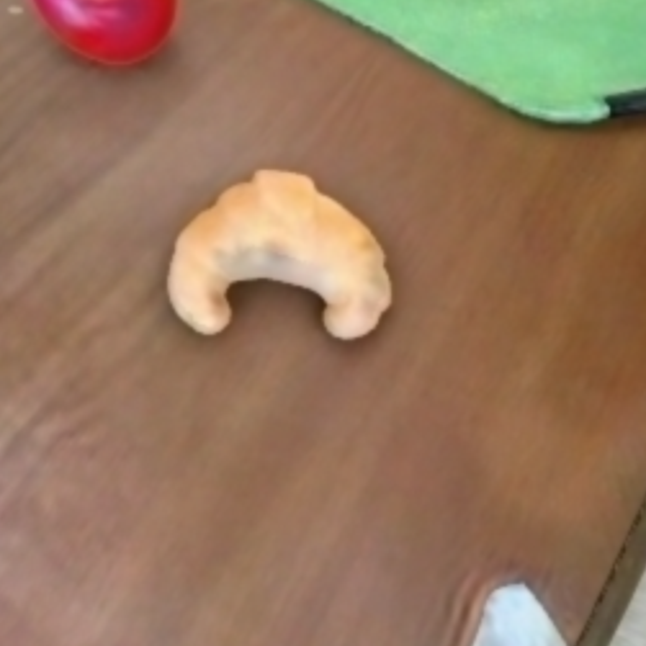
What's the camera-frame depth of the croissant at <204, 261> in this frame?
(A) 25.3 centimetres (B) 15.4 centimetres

(B)

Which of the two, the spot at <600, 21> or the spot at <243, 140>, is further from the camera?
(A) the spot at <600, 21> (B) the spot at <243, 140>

(A)

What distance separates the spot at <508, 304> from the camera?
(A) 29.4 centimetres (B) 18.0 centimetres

(B)

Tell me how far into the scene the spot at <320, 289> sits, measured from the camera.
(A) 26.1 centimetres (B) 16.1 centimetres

(B)

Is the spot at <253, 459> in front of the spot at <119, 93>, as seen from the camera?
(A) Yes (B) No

(A)

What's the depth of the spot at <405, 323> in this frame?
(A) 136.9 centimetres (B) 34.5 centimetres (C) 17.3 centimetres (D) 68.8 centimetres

(C)

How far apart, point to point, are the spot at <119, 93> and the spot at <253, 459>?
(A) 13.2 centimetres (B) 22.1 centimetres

(A)

